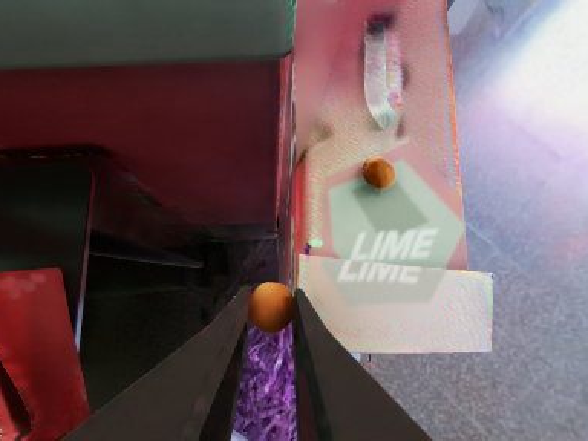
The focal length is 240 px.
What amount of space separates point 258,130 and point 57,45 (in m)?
0.162

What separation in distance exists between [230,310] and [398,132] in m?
0.153

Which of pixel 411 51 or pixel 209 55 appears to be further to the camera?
pixel 411 51

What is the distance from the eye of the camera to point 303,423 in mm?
78

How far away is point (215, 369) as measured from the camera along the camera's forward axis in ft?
0.182

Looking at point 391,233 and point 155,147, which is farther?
point 155,147

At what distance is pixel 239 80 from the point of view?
0.196 metres

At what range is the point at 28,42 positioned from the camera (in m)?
0.137

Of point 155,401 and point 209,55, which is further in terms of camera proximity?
point 209,55

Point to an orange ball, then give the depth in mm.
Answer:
(268, 319), 99 mm

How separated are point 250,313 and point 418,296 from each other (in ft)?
0.303

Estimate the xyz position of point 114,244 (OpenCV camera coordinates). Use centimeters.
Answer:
(-31.2, 4.0, 40.6)

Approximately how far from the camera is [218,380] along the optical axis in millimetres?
59

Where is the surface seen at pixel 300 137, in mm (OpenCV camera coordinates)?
(4, -55, 159)

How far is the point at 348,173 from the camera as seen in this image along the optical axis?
15.5cm

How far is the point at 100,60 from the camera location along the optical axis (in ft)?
0.504

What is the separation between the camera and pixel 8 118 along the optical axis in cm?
20.6

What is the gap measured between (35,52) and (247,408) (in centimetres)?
64.3
